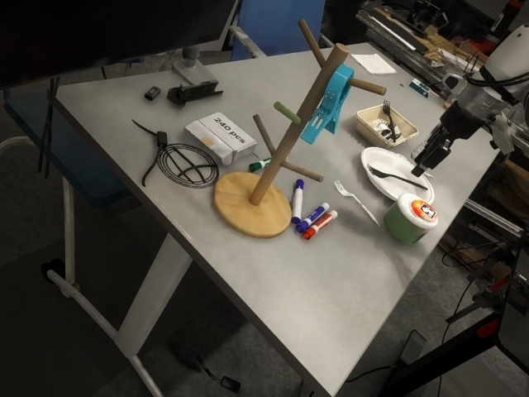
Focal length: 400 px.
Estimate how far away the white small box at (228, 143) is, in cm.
85.4
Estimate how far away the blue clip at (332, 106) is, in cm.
56.2
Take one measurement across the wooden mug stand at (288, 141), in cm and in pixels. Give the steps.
True size ≈ 35.7 cm
Endpoints: (242, 233), (340, 43)
Size in pixels = √((340 − 242)² + (233 − 43)²) = 214 px
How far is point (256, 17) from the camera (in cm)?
161.8
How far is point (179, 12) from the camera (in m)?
0.685
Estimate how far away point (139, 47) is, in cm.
66.1
